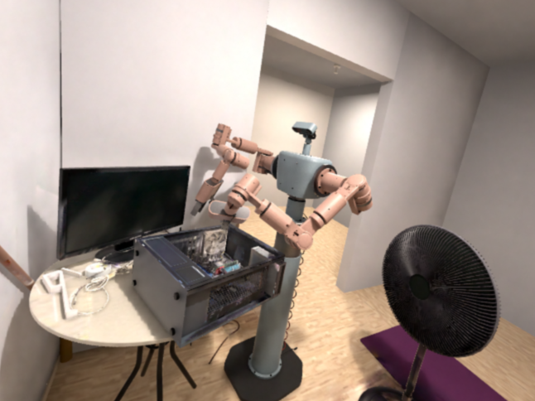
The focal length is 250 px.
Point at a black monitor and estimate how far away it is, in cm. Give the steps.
Pixel: (137, 205)
Edges: (58, 213), (184, 213)
Span in the image = 184 - 58 = 126 px
True span ~ 56.1 cm
Distance from the camera = focal length * true span / span in the image = 250 * 56.1 / 126 = 111.3 cm
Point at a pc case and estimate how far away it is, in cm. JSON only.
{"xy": [179, 303], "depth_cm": 73.2}
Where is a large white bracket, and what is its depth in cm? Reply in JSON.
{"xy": [71, 314], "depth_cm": 76.1}
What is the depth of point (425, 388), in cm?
162.9
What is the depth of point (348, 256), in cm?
253.3
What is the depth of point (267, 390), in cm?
140.2
